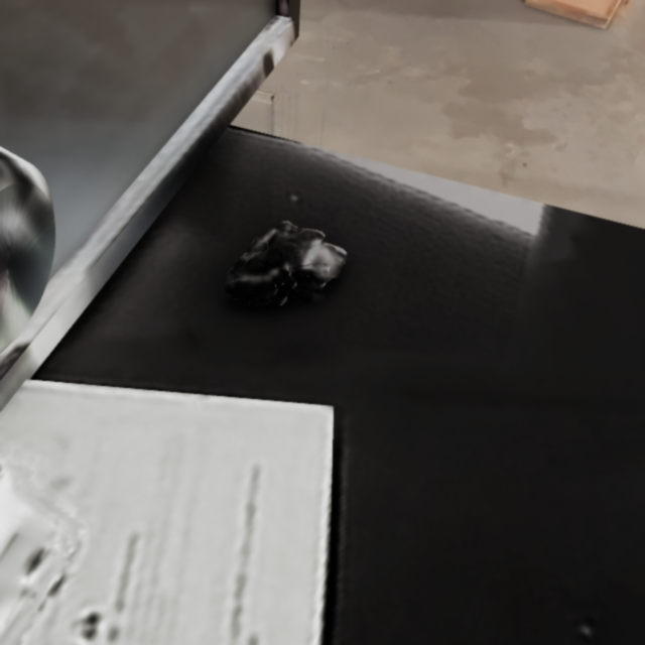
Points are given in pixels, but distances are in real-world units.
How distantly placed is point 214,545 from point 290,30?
0.222 meters

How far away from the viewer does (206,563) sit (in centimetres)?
21.1

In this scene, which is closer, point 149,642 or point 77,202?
point 149,642

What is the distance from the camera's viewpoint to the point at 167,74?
293 millimetres

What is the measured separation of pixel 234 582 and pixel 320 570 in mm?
19

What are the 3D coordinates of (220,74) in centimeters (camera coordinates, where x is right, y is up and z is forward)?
(-3.5, 8.5, 33.3)

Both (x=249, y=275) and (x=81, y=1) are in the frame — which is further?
(x=249, y=275)

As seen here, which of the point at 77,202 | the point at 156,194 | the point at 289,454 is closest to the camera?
the point at 289,454

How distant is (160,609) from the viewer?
0.203 metres

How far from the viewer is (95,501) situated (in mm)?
221

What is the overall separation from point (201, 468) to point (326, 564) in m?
0.038

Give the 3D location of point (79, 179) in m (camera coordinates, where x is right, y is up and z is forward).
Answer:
(-0.065, 0.038, 0.259)

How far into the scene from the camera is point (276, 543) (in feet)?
0.708

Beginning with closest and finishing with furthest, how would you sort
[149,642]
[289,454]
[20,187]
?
[20,187], [149,642], [289,454]

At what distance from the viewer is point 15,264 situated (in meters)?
0.146

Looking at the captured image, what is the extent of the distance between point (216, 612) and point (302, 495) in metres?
0.035

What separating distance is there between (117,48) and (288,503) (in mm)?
129

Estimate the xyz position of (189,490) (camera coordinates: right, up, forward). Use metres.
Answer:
(-0.031, -0.039, 0.225)

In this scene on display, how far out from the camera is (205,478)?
0.746 feet

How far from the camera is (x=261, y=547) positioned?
21.5cm

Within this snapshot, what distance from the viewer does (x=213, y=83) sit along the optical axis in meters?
0.330

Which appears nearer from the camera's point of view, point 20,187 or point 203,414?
point 20,187
